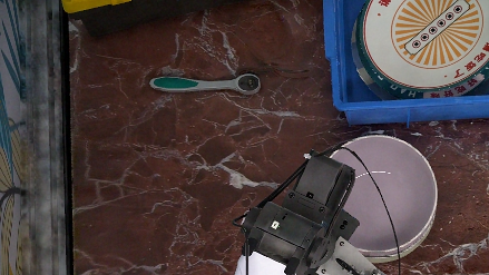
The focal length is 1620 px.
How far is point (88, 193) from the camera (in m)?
2.162
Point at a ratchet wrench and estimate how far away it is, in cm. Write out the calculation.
Location: (243, 85)
Edges: (149, 84), (260, 84)
Apparent size = 260 - 149 = 111 px
True size ≈ 15.1 cm
Distance from the camera = focal length · true size / apparent size = 1620 · 15.1 / 111 = 220.4 cm
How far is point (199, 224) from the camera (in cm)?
214.7
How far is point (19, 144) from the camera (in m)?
2.215
